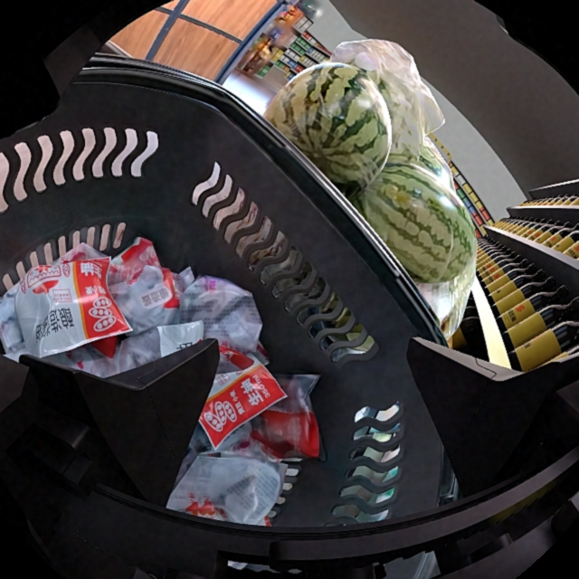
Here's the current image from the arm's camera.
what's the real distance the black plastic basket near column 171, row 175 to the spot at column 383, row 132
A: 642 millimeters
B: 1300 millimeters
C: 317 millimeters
C
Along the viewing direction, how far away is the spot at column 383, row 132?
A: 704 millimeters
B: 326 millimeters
B
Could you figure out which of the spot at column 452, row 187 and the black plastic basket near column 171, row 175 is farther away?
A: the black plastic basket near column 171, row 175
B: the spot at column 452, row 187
B
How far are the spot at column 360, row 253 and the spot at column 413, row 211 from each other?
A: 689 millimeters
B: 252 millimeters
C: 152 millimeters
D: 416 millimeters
B
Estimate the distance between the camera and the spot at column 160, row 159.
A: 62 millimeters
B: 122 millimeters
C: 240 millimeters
C
